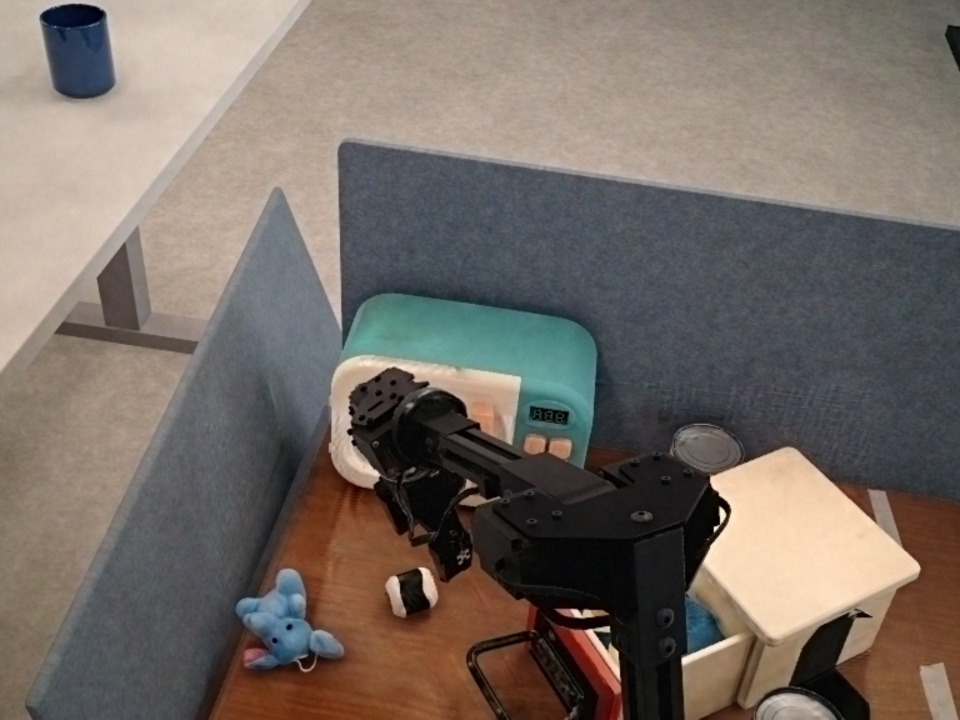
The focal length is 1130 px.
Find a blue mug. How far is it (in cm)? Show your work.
Position in the image: (94, 76)
Opposite edges: (70, 4), (86, 98)
Apparent size = √((86 - 70)² + (98 - 4)²) = 95 px
Real size ≈ 12.2 cm
Distance from the camera = focal length × real size / apparent size = 1130 × 12.2 / 95 = 145.1 cm
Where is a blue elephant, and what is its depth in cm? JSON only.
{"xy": [276, 630], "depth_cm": 84.5}
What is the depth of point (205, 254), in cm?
245.5
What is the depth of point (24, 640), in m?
1.646
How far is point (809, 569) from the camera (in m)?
0.828
